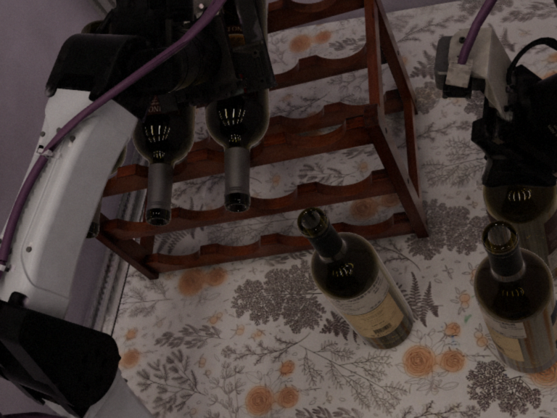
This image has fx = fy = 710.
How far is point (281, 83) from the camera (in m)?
1.015
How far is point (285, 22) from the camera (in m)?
0.912
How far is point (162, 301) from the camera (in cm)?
107.2
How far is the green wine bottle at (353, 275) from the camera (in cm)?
76.3
